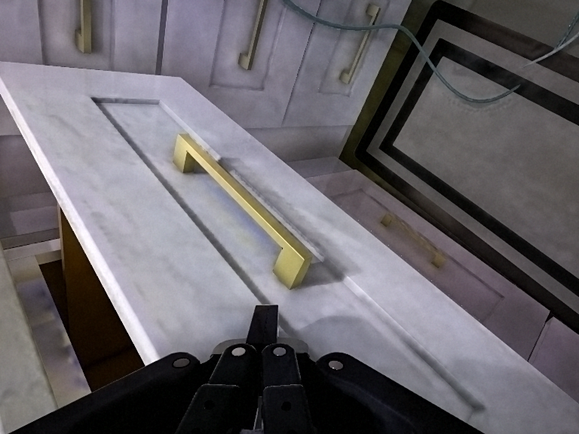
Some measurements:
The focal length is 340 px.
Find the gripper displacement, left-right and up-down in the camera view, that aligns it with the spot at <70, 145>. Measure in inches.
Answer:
left: 5.8 inches; up: 3.3 inches
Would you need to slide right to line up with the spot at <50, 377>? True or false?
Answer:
false
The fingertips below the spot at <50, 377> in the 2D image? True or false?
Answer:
false
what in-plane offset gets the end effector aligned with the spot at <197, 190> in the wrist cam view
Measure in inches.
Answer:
left: 2.3 inches; up: 2.0 inches
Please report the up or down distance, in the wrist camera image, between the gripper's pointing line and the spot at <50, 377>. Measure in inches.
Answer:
down: 5.4 inches
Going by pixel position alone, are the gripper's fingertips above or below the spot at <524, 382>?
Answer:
above
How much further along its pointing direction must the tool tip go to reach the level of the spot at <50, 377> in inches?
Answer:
5.8 inches
